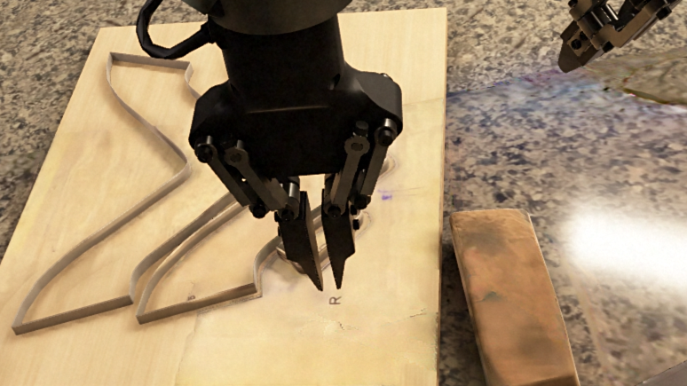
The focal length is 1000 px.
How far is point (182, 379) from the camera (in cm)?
53.4
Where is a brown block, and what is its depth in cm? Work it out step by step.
Position in the image: (485, 259)
Edge pixels: (471, 321), (557, 300)
Size in the image = √((557 - 471)² + (321 - 300)²) = 89 px
Real size ≈ 4.6 cm
Depth = focal length × real size / size in the image = 1000 × 4.6 / 89 = 51.7 cm
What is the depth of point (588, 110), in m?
0.663
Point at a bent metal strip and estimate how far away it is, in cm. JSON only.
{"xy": [72, 315], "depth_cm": 57.0}
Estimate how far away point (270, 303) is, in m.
0.563
